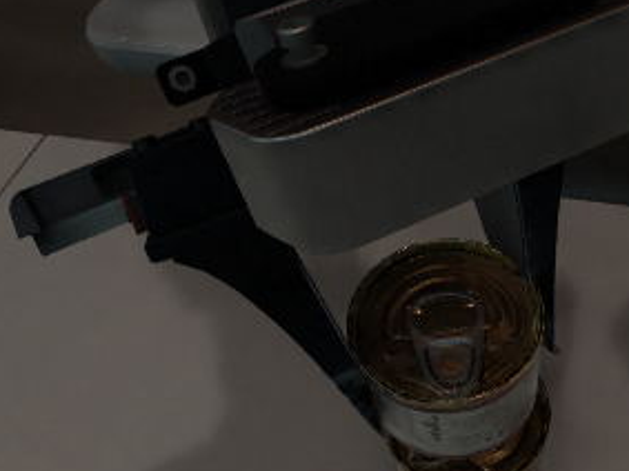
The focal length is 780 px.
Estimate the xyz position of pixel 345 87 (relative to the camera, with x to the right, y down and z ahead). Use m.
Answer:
(0.005, -0.021, 0.111)

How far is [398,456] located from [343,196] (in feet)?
0.489

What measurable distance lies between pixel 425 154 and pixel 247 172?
0.027 metres

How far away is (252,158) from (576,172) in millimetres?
564

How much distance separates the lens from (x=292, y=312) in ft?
0.647

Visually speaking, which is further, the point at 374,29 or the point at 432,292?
the point at 432,292

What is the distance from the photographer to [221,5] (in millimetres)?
185

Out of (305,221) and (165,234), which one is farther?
(165,234)

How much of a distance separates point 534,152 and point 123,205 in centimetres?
11.2

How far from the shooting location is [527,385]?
0.682 ft

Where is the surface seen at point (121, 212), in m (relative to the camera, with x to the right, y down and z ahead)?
(-0.046, -0.006, 0.199)

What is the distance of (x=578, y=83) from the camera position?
0.117 metres

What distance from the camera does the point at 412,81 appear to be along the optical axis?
0.112 meters

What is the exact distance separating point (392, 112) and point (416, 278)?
0.396 ft

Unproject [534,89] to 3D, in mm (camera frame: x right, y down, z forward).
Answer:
(33, -22, 115)

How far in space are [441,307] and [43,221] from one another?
105mm

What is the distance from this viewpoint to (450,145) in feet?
0.380

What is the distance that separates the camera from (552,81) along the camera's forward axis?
11.5 centimetres

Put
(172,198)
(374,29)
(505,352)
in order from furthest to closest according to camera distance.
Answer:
(505,352) > (172,198) > (374,29)

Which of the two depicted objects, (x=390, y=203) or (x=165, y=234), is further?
(x=165, y=234)

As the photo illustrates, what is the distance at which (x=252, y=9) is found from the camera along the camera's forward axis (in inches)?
7.19

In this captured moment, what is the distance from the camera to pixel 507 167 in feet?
0.397

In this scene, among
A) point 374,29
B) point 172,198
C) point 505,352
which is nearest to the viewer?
point 374,29
